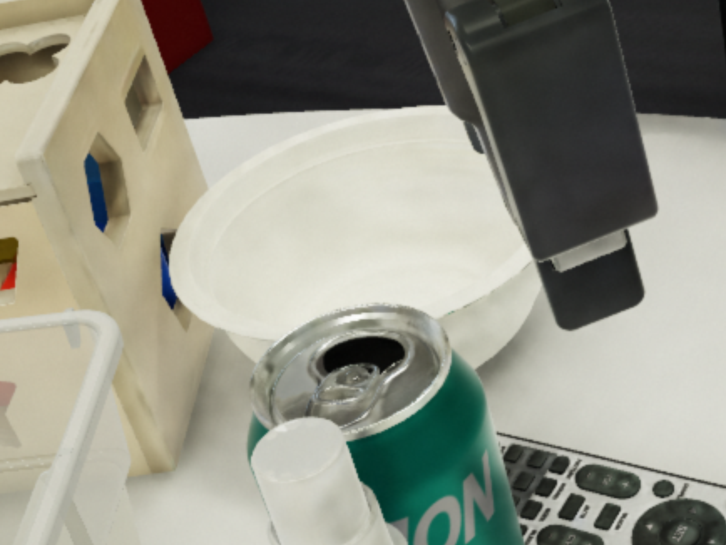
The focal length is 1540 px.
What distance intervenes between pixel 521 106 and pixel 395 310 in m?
0.146

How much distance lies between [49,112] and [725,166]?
11.50 inches

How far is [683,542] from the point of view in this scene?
1.498ft

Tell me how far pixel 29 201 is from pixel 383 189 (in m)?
0.180

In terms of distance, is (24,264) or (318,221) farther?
(318,221)

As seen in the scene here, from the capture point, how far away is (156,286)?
1.921ft

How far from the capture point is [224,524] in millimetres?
548

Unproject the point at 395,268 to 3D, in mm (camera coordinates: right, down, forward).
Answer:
(14, -2, 639)

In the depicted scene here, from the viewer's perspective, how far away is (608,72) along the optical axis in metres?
0.276

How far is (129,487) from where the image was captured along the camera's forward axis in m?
0.577

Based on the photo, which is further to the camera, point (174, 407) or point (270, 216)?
point (270, 216)

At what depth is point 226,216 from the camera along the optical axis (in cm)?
61.4

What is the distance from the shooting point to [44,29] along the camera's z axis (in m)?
0.611

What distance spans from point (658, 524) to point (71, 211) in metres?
0.217

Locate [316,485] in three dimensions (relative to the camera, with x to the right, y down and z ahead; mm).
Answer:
(-8, 37, 268)

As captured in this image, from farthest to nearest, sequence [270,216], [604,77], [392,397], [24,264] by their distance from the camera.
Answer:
[270,216] > [24,264] > [392,397] > [604,77]

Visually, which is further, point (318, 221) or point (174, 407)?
point (318, 221)

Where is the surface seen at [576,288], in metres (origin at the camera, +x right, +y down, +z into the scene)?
(0.048, 0.004, 0.347)

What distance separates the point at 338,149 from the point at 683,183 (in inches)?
5.82

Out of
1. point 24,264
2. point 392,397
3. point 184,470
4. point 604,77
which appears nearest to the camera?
point 604,77

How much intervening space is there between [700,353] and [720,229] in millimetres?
78

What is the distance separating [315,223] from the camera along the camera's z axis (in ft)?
2.113

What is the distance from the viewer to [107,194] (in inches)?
22.52
